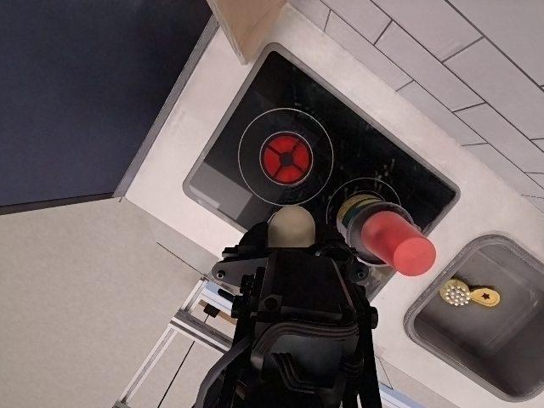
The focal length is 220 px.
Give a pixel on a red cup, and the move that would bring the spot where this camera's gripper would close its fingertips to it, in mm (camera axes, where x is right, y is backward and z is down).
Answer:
(414, 258), offset (83, 58, 10)

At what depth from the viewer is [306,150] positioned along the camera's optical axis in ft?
0.796

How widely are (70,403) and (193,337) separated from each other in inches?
61.94

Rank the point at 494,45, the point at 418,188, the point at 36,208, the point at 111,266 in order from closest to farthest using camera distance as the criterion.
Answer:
1. the point at 494,45
2. the point at 418,188
3. the point at 36,208
4. the point at 111,266

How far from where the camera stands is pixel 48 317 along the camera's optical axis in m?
1.176

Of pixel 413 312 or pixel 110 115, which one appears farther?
pixel 110 115

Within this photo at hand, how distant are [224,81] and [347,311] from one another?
0.254m

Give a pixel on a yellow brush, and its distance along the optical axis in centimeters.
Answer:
(461, 293), 30.5 centimeters

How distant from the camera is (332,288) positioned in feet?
0.221

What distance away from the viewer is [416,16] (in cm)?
13.7

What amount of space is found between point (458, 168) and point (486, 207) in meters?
0.063

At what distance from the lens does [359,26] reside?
180 mm

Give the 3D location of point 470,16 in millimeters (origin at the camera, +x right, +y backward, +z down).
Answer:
(116, -115, -109)

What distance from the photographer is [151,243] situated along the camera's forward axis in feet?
3.438

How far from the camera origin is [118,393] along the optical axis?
4.081 ft

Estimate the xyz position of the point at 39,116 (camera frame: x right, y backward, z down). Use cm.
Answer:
(-28.7, -30.3, -11.0)

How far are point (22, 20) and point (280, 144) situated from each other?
27.7 centimetres

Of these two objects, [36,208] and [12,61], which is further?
[36,208]

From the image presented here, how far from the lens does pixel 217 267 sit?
0.144 metres
